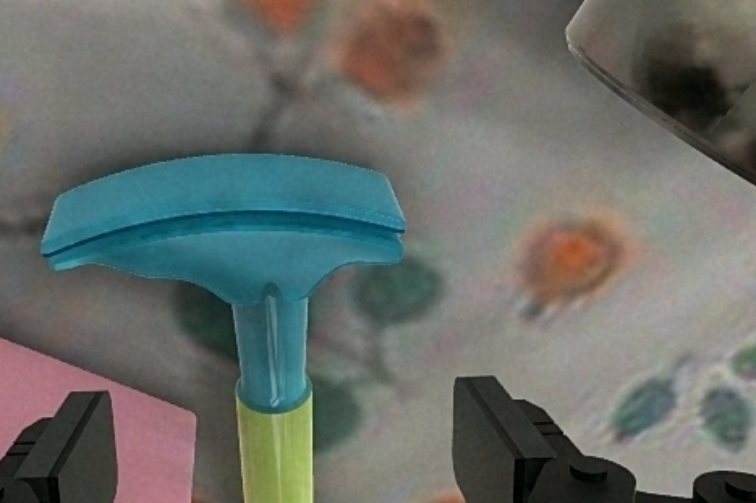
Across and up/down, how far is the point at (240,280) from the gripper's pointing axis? 9 mm left; 25 mm up
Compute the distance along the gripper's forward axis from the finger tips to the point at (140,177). 27 mm
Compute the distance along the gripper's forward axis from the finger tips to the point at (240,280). 21 mm
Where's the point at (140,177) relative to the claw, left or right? left
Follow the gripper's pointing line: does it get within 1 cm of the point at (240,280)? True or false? false
